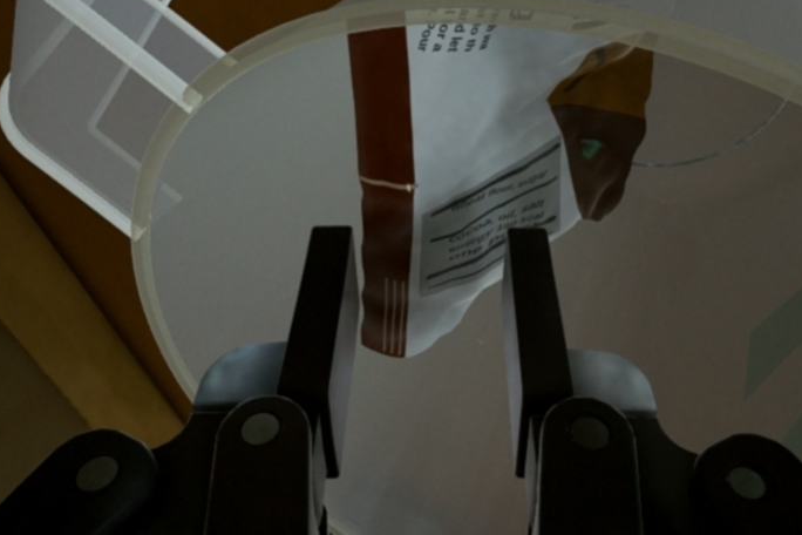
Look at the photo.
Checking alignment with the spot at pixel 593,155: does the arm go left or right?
Right.

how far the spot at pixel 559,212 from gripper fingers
Approximately 6.5 centimeters.

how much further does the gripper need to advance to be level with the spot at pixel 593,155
Approximately 6.3 centimeters.

